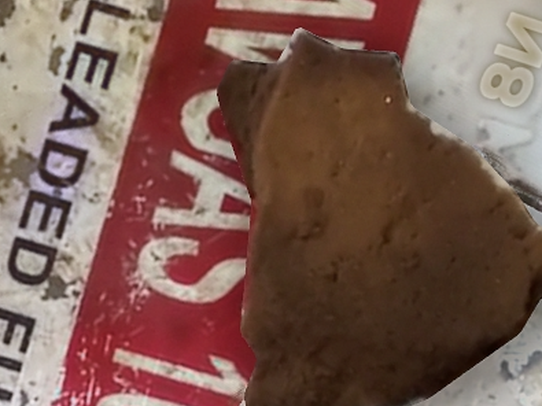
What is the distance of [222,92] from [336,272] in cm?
5.6

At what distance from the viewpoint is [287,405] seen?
75.0cm

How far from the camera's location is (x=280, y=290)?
0.743 meters

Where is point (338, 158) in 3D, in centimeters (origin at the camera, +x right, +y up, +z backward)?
(1.7, 1.1, -74.3)

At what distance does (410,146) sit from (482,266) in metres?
0.036

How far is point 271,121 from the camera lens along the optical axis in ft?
2.451

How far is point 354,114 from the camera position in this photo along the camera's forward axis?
2.443ft

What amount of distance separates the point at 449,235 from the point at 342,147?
3.5cm

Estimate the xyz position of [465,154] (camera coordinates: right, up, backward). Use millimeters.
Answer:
(50, 13, -748)

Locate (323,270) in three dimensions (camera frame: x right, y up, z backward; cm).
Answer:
(1.3, -1.7, -74.2)

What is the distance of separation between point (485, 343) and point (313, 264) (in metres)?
0.049

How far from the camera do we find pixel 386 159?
743mm

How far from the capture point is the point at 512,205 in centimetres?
74.8

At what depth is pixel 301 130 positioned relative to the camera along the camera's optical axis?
74.5 centimetres

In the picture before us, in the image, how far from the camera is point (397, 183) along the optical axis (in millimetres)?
743

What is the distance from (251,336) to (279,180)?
4.1 cm

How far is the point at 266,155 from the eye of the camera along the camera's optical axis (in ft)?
2.446

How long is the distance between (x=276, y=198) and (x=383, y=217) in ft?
0.091
